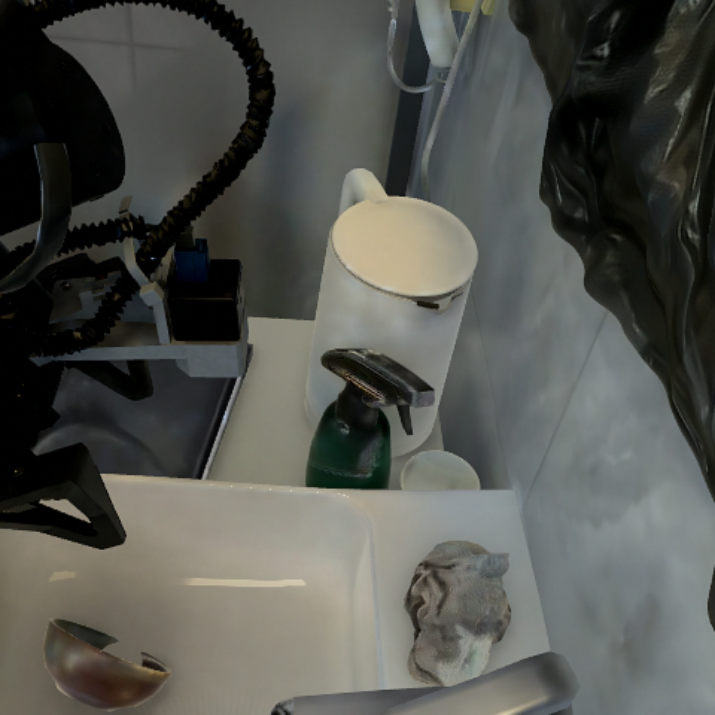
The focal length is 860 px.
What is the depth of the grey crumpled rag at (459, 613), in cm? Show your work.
Actual size ≈ 7.3 cm
Edge pixels: (408, 613), (510, 613)
Size in the image = 510 − 408 = 102 px
Distance from the camera = focal length × actual size / size in the image = 860 × 7.3 / 102 = 61.5 cm
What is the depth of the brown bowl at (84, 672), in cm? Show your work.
Actual size ≈ 8.3 cm
Edge pixels: (43, 643), (151, 695)
Size in the image = √((151 − 43)² + (695 − 643)²) = 120 px
Distance from the camera = focal length × actual size / size in the image = 860 × 8.3 / 120 = 59.5 cm
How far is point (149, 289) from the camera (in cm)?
34.3
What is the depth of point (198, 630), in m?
0.675
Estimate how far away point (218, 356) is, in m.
0.377
